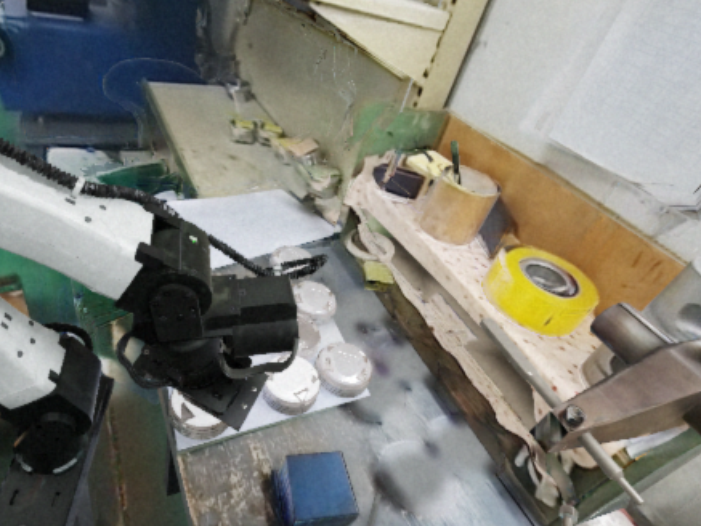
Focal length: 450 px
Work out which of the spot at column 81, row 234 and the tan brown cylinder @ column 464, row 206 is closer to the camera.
The spot at column 81, row 234.
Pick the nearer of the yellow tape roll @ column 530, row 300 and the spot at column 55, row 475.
The spot at column 55, row 475.
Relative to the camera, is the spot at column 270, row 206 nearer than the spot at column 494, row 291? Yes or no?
No.
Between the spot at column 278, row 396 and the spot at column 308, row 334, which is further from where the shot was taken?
The spot at column 308, row 334.
